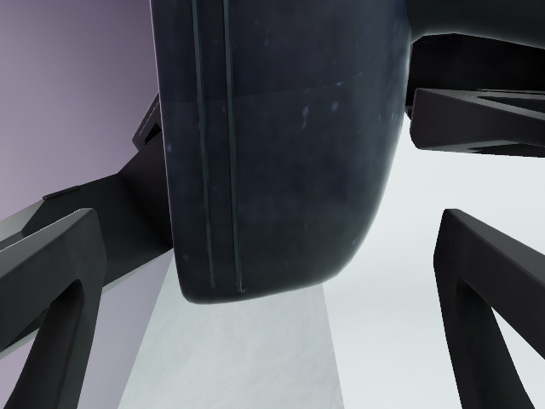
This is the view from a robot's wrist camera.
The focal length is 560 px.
### Point <198, 9> sits on which side of the fingers, left or right? Reply in plain English.
Relative to my fingers, point <198, 9> is on my left.

### Quick check: fingertips to point <201, 158>, along the approach axis, how far? Reply in plain English.
The forward distance from the fingertips along the approach axis to point <201, 158> is 7 mm.

### Tell me the sideways offset of point <201, 158> relative to the end effector. Reply in plain English.
The left/right displacement of point <201, 158> relative to the tool tip is 14 mm left.

